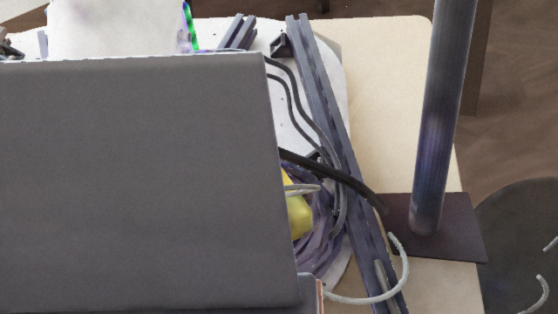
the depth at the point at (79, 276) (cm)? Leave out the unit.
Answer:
55.5
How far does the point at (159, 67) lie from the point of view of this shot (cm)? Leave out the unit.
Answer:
43.8
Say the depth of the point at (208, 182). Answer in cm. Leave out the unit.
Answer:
49.3
